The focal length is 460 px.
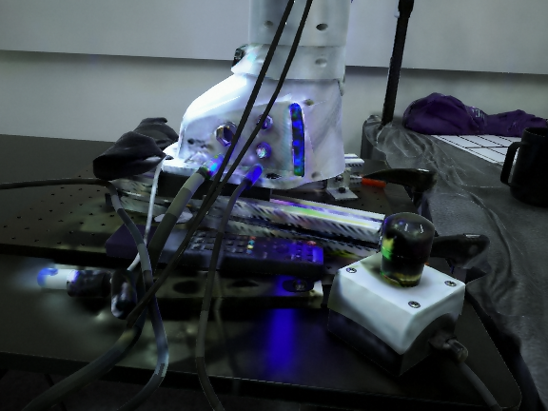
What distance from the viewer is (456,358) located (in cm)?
33.2

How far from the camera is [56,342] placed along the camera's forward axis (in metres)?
0.35

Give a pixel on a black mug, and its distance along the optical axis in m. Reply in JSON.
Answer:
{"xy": [538, 152], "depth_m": 0.654}

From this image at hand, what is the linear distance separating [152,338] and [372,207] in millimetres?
353

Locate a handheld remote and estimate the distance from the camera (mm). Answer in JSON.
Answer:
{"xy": [268, 260], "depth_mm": 432}

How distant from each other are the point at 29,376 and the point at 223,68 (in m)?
1.01

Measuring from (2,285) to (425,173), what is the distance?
21.74 inches

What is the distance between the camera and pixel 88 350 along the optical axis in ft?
1.12

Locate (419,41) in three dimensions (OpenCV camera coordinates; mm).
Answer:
(359, -407, 1156)

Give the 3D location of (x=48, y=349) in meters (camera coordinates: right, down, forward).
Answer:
(-0.171, 0.110, 0.339)

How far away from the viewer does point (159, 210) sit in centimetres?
53.4

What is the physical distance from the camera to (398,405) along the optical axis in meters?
0.32

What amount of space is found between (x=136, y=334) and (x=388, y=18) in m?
1.05

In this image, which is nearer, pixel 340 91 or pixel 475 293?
pixel 475 293

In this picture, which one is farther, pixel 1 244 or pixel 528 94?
pixel 528 94

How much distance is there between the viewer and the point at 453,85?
1.21 metres

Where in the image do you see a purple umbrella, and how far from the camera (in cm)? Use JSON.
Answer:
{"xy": [436, 109], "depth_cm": 107.3}

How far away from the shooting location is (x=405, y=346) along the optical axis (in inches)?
12.81

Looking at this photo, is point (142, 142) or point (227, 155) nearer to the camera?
point (227, 155)

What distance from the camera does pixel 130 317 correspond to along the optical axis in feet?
1.00

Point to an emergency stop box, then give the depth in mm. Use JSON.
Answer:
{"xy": [397, 326], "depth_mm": 326}
